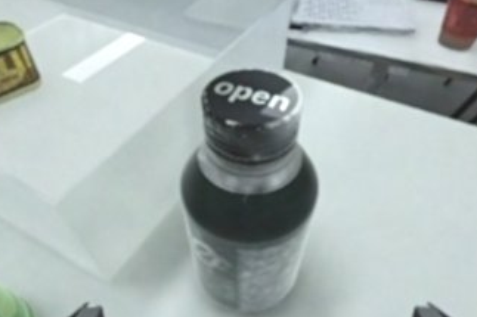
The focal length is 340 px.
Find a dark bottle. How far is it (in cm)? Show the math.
Position in the image: (262, 252)
Opposite edges: (186, 221), (309, 227)
Apparent size = sqrt((309 - 186)**2 + (227 - 221)**2) = 123 px
True size ~ 5.6 cm
Distance from the camera = focal length * true size / apparent size = 340 * 5.6 / 123 = 15.5 cm
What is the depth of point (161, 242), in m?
0.24
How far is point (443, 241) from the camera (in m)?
0.24
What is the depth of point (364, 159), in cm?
29.2
